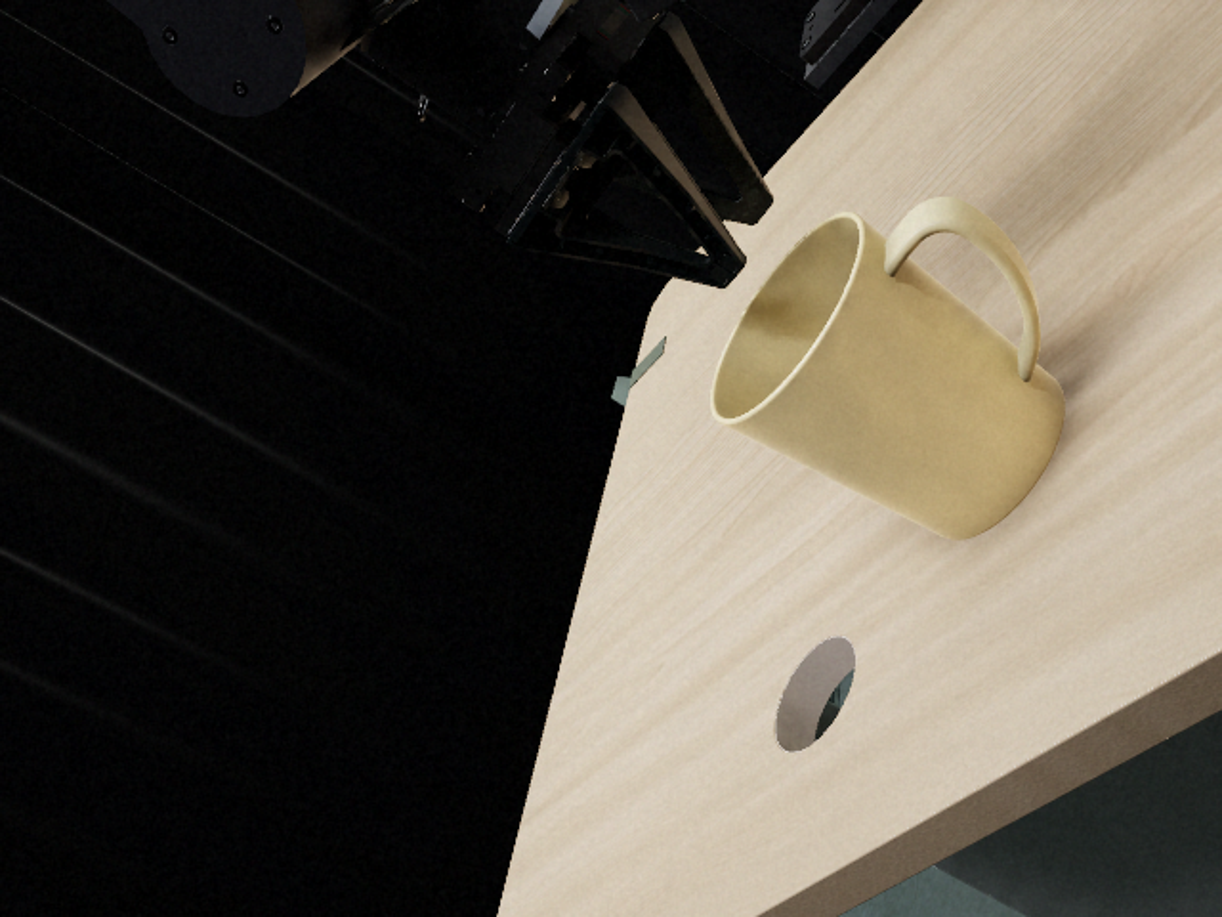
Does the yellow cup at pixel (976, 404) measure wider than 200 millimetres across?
No
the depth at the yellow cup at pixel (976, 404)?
Around 493 millimetres
